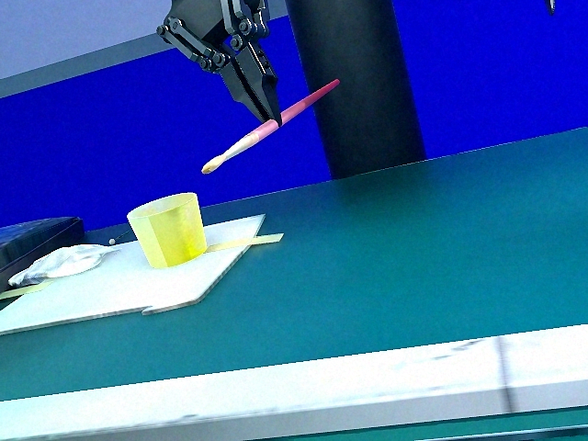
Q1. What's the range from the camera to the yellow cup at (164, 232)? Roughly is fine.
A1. approximately 56cm

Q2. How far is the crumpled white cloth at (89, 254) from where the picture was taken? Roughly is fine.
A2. approximately 65cm

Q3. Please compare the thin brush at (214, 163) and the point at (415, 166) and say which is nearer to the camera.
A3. the thin brush at (214, 163)

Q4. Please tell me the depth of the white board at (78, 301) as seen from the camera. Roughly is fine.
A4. approximately 55cm

